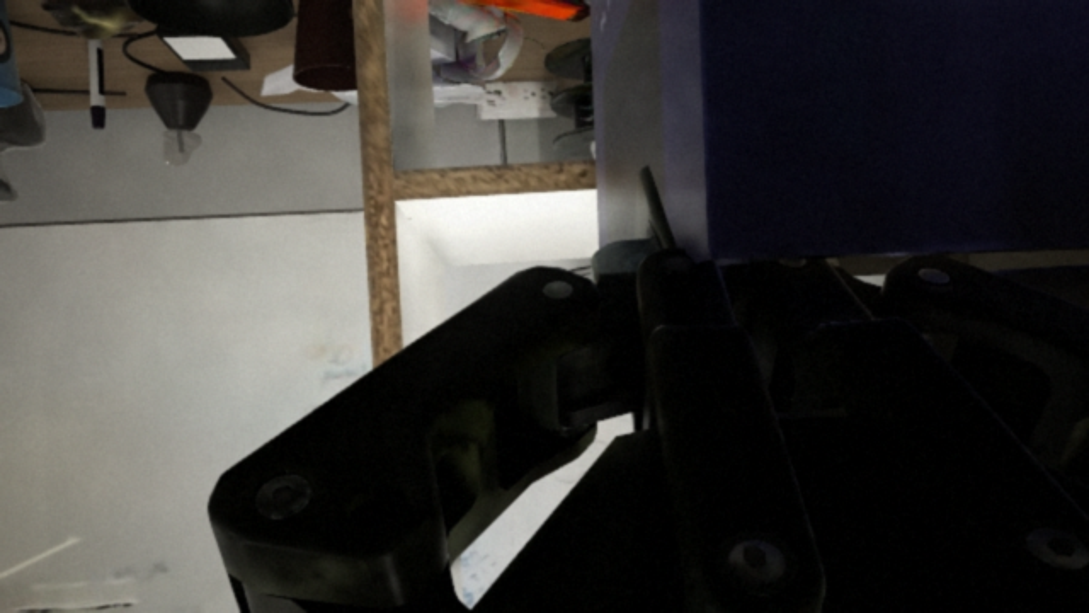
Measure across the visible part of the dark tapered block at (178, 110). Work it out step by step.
Actual size ≈ 14.2 cm
Opposite edges: (178, 71), (178, 166)
Size in pixels = 166 - 71 = 95 px
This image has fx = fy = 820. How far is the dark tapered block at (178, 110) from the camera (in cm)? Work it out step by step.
Depth = focal length * actual size / size in pixels = 820 * 14.2 / 95 = 122.6 cm
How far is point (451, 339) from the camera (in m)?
0.102
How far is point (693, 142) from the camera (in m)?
0.112
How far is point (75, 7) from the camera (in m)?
0.946
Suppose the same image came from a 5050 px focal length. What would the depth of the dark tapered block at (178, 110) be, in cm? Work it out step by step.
Depth = focal length * actual size / size in pixels = 5050 * 14.2 / 95 = 754.8 cm
